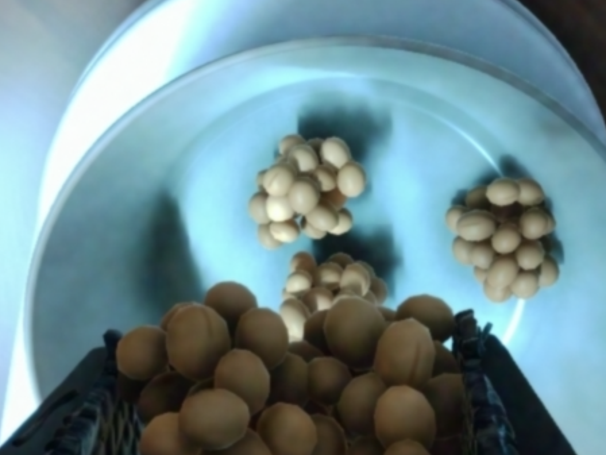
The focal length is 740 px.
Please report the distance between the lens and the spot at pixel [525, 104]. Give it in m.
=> 0.124 m
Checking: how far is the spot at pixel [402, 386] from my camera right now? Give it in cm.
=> 7.5 cm
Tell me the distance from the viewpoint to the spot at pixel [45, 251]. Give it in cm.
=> 13.1 cm
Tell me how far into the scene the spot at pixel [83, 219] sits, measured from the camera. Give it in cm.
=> 13.8 cm
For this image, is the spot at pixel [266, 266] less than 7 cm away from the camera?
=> nope
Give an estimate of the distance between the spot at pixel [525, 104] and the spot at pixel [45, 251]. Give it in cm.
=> 8.7 cm
